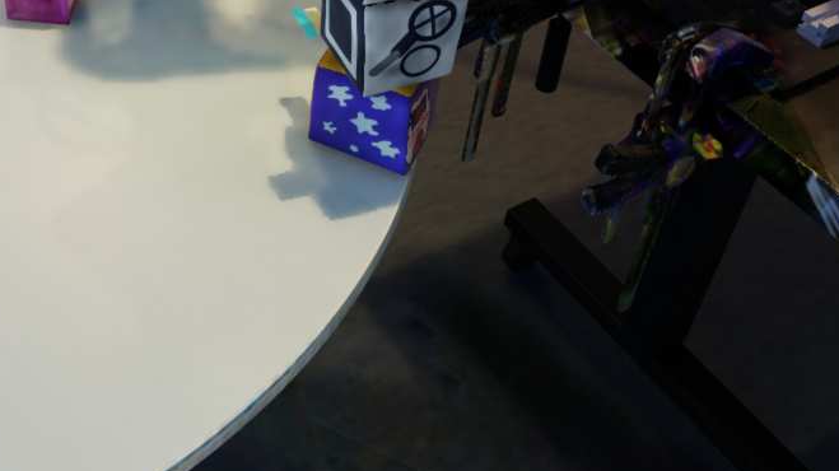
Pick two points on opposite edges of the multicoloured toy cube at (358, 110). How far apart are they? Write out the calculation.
Real size ~ 9.9 cm
Edges: (311, 98), (430, 128)
Size in pixels = sqrt((430 - 311)**2 + (128 - 98)**2) = 123 px
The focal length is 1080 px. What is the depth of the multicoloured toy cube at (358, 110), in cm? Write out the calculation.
Distance from the camera = focal length * real size / size in pixels = 1080 * 9.9 / 123 = 86.9 cm
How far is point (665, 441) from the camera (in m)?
1.51
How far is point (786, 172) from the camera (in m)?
0.84
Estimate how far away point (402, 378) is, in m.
1.55
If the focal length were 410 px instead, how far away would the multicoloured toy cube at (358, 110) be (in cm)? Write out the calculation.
Distance from the camera = focal length * real size / size in pixels = 410 * 9.9 / 123 = 33.0 cm
